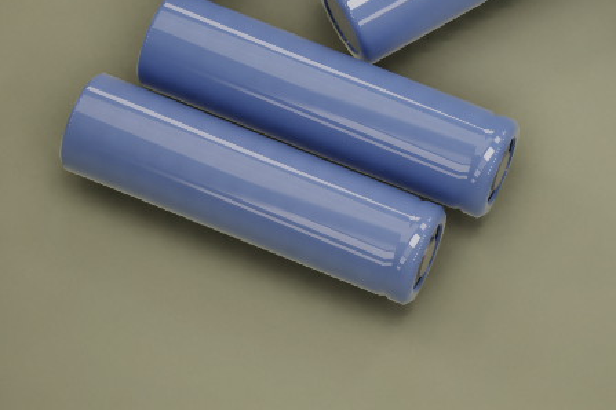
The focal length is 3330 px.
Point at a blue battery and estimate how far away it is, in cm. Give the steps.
Pixel: (352, 207)
Opposite edges: (69, 114), (434, 260)
Apparent span = sqrt((434 - 69)^2 + (260 - 114)^2) = 393 px
Actual span: about 6.7 cm
Distance = focal length * actual span / apparent span = 3330 * 6.7 / 393 = 56.8 cm
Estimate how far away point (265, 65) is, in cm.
56.7
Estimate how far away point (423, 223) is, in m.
0.56
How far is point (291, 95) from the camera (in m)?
0.57
